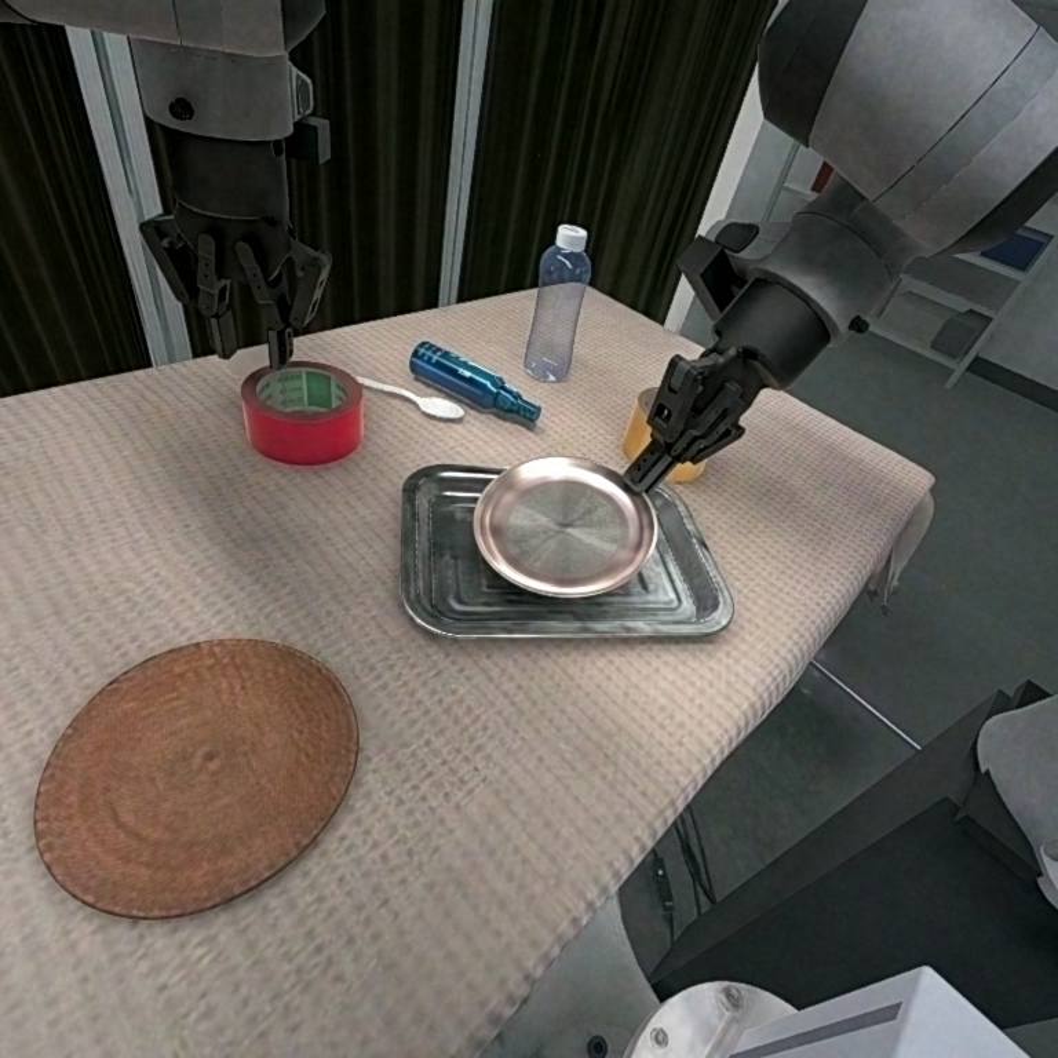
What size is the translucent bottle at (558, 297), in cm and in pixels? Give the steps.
Physical size ≈ 14.4 cm
Opposite edges: (540, 380), (569, 250)
Size in pixels = √((569 − 540)² + (380 − 250)²) = 133 px
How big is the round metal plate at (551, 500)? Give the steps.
Physical size ≈ 14.2 cm
Opposite edges: (472, 526), (658, 526)
Size in pixels = 658 − 472 = 186 px
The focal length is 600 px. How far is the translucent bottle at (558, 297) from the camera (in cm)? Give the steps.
Distance = focal length × physical size / size in pixels = 600 × 14.4 / 133 = 65.0 cm
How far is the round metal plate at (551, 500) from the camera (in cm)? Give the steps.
Distance = focal length × physical size / size in pixels = 600 × 14.2 / 186 = 45.8 cm
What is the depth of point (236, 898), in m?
0.287
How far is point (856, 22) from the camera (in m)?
0.294
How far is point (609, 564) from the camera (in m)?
0.443
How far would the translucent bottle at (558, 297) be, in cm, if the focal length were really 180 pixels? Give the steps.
Distance = focal length × physical size / size in pixels = 180 × 14.4 / 133 = 19.5 cm
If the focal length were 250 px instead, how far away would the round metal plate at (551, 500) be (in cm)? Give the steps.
Distance = focal length × physical size / size in pixels = 250 × 14.2 / 186 = 19.1 cm
